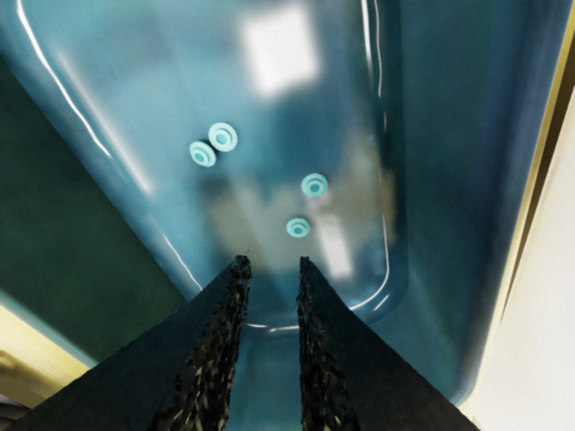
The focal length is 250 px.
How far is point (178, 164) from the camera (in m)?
0.109
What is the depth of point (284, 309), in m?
0.161
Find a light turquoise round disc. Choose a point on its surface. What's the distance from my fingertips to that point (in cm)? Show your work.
Where the fingertips would meet: pixel (274, 269), depth ≈ 9.9 cm
Light turquoise round disc: pixel (302, 227), depth ≈ 12.0 cm
Forward = object depth − fingertip depth = 12.0 − 9.9 = 2.1 cm
Right of the fingertips ≈ 1.2 cm
Down from the fingertips ≈ -1.6 cm
Straight-line distance = √(forward² + right² + down²) = √(2.1² + 1.2² + (-1.6)²) = 2.9 cm
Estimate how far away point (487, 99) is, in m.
0.045
